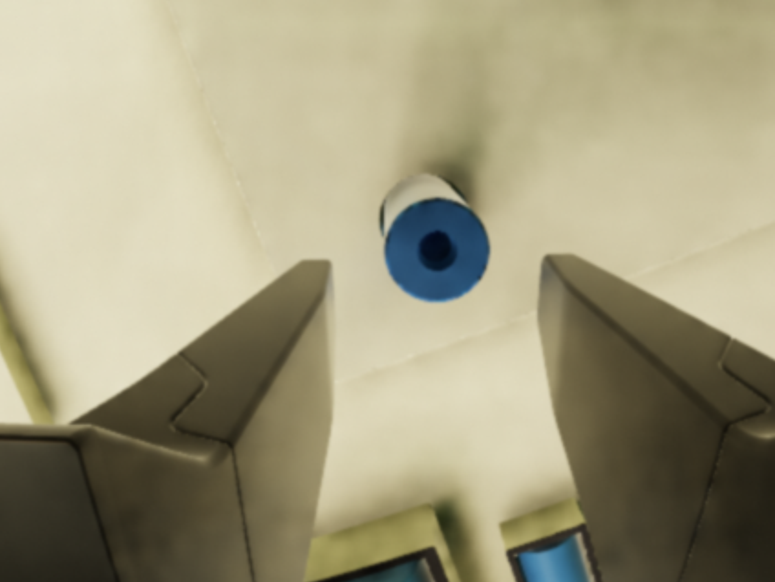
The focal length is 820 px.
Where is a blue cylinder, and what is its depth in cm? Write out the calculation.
Pixel: (428, 231)
Opposite edges: (384, 237), (487, 237)
Span in pixels = 487 - 384 = 103 px
Real span ≈ 1.5 cm
Distance from the camera = focal length × real span / span in pixels = 820 × 1.5 / 103 = 11.9 cm
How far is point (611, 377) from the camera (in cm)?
8.0
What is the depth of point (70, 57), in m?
0.167
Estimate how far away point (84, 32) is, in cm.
16.6
